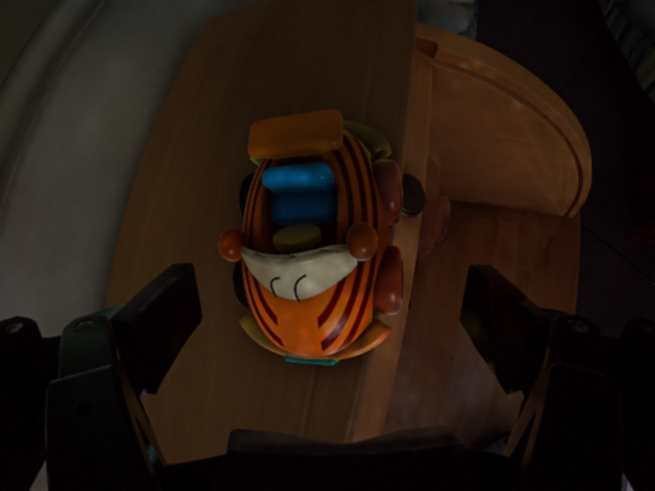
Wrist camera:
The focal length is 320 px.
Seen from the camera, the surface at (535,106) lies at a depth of 26.1 cm.
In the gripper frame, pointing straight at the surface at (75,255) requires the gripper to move down.
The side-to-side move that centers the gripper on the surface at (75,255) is 24.7 cm left.
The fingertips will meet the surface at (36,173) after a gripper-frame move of 25.5 cm left, 4.7 cm up and 9.9 cm forward.
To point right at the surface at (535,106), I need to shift 21.8 cm right and 10.4 cm up.
